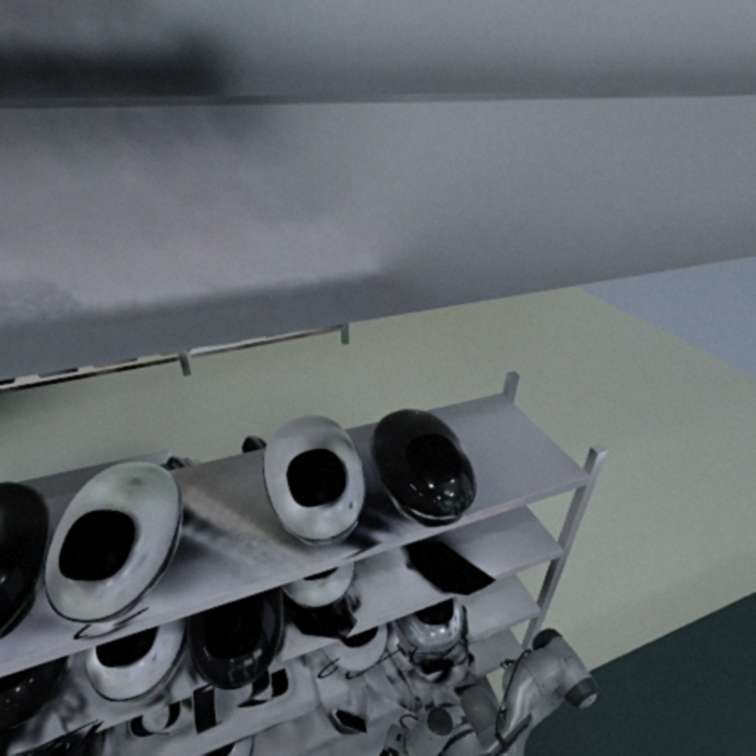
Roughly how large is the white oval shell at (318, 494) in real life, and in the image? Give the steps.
Actual size ≈ 43.7 cm
Opposite edges: (299, 416), (331, 544)
Size in pixels = √((331 - 299)² + (544 - 416)²) = 132 px
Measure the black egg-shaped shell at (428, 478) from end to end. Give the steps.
Actual size ≈ 42.7 cm
Opposite edges: (395, 412), (451, 523)
Size in pixels = √((451 - 395)² + (523 - 412)²) = 124 px
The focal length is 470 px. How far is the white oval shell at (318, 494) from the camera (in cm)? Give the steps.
Depth = focal length · actual size / size in pixels = 470 · 43.7 / 132 = 155.6 cm
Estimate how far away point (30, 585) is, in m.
1.24
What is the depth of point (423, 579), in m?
1.85
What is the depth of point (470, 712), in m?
1.50
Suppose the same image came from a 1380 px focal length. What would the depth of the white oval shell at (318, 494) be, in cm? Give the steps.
Depth = focal length · actual size / size in pixels = 1380 · 43.7 / 132 = 456.9 cm
